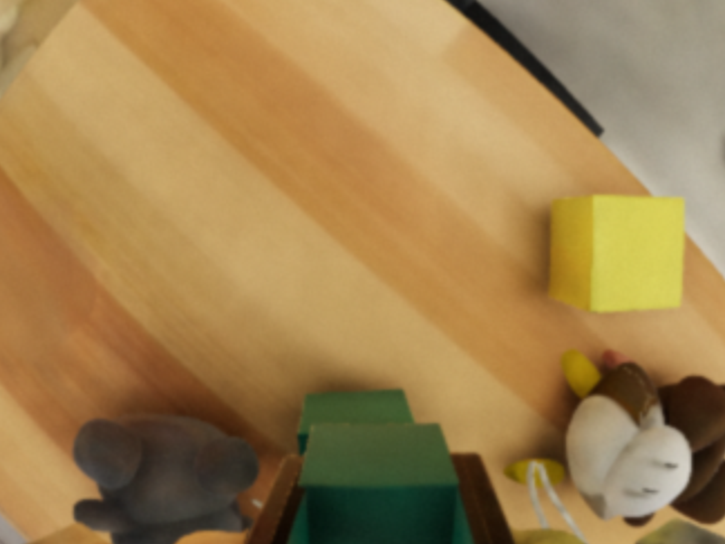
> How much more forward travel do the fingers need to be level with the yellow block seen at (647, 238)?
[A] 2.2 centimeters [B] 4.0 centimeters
A
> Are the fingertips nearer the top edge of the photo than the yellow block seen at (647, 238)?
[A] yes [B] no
B
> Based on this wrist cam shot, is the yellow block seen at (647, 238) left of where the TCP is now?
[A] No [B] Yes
A
